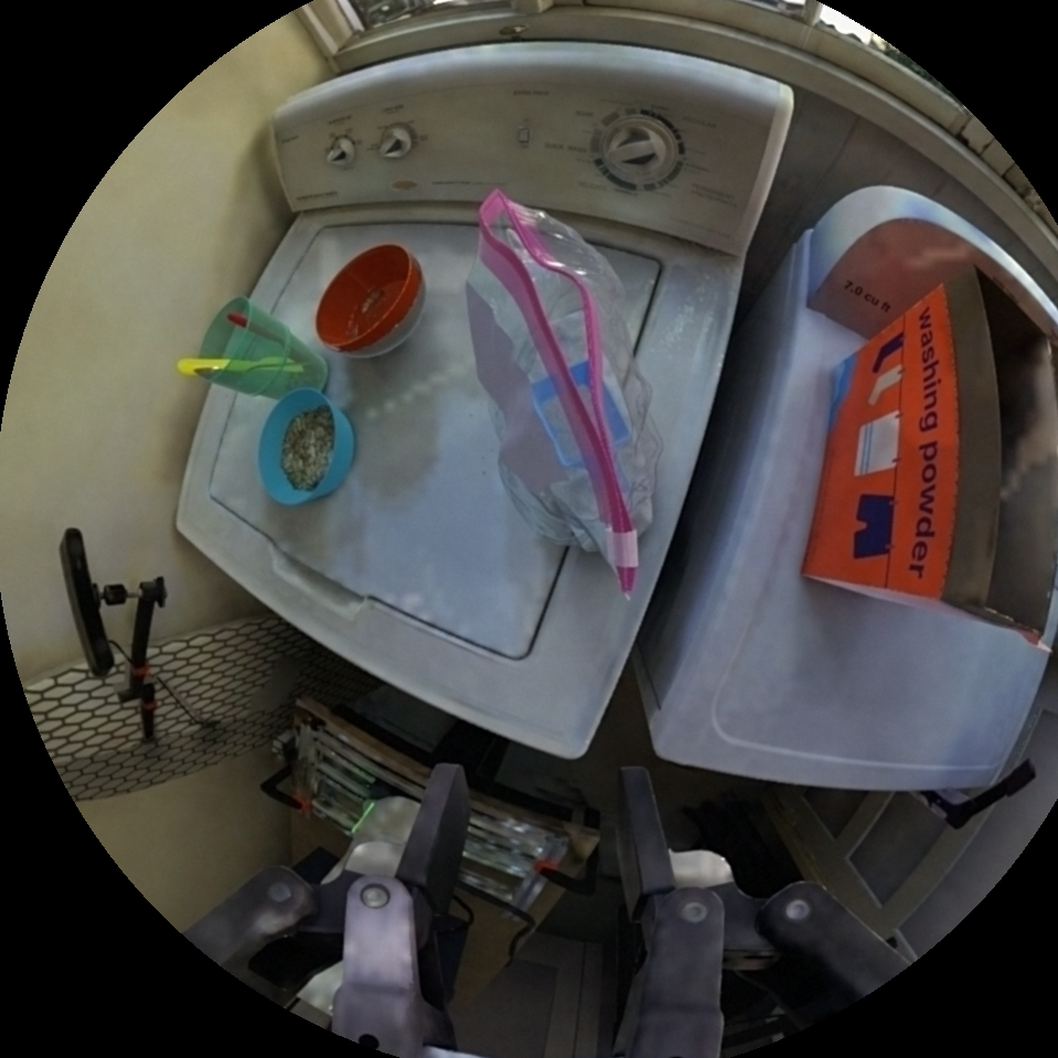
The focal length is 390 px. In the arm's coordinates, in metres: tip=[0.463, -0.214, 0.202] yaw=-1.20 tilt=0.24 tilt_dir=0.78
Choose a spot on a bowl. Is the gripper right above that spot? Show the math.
Bowl: pixel (408, 324)
Where the gripper would land: (586, 606)
Error right in the picture ~ -0.158 m
Error up in the picture ~ 0.255 m
Picture right, in the arm's axes = (cos(yaw), sin(yaw)) = (cos(-1.20), sin(-1.20)) = (0.362, -0.932)
Picture up, in the arm's axes = (-sin(yaw), cos(yaw)) = (0.932, 0.362)
Move = error right * picture right + error up * picture up = -0.158 * (0.362, -0.932) + 0.255 * (0.932, 0.362) = (0.180, 0.240) m
Target = tip + move = (0.463, -0.214) + (0.180, 0.240) = (0.643, 0.026) m
Distance to move = sqrt(0.180**2 + 0.240**2) = 0.300 m
Lined up (within 0.02 m)? 0.300 >= 0.02, so no
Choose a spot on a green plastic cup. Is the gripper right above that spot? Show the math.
Green plastic cup: pixel (256, 348)
Where the gripper would land: (586, 606)
Error right in the picture ~ -0.283 m
Error up in the picture ~ 0.226 m
Picture right, in the arm's axes = (cos(yaw), sin(yaw)) = (cos(-1.20), sin(-1.20)) = (0.362, -0.932)
Picture up, in the arm's axes = (-sin(yaw), cos(yaw)) = (0.932, 0.362)
Move = error right * picture right + error up * picture up = -0.283 * (0.362, -0.932) + 0.226 * (0.932, 0.362) = (0.108, 0.346) m
Target = tip + move = (0.463, -0.214) + (0.108, 0.346) = (0.571, 0.132) m
Distance to move = sqrt(0.108**2 + 0.346**2) = 0.362 m
Lined up (within 0.02 m)? 0.362 >= 0.02, so no
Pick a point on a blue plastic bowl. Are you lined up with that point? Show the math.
Blue plastic bowl: pixel (273, 433)
Where the gripper would land: (586, 606)
Error right in the picture ~ -0.337 m
Error up in the picture ~ 0.171 m
Picture right, in the arm's axes = (cos(yaw), sin(yaw)) = (cos(-1.20), sin(-1.20)) = (0.362, -0.932)
Picture up, in the arm's axes = (-sin(yaw), cos(yaw)) = (0.932, 0.362)
Move = error right * picture right + error up * picture up = -0.337 * (0.362, -0.932) + 0.171 * (0.932, 0.362) = (0.037, 0.376) m
Target = tip + move = (0.463, -0.214) + (0.037, 0.376) = (0.500, 0.162) m
Distance to move = sqrt(0.037**2 + 0.376**2) = 0.378 m
Lined up (within 0.02 m)? 0.378 >= 0.02, so no
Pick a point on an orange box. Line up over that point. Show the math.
Orange box: pixel (915, 470)
Where the gripper would land: (586, 606)
Error right in the picture ~ 0.232 m
Error up in the picture ~ 0.105 m
Picture right, in the arm's axes = (cos(yaw), sin(yaw)) = (cos(-1.20), sin(-1.20)) = (0.362, -0.932)
Picture up, in the arm's axes = (-sin(yaw), cos(yaw)) = (0.932, 0.362)
Move = error right * picture right + error up * picture up = 0.232 * (0.362, -0.932) + 0.105 * (0.932, 0.362) = (0.182, -0.178) m
Target = tip + move = (0.463, -0.214) + (0.182, -0.178) = (0.645, -0.392) m
Distance to move = sqrt(0.182**2 + (-0.178)**2) = 0.255 m
Lined up to begin with (within 0.02 m)? 0.255 >= 0.02, so no
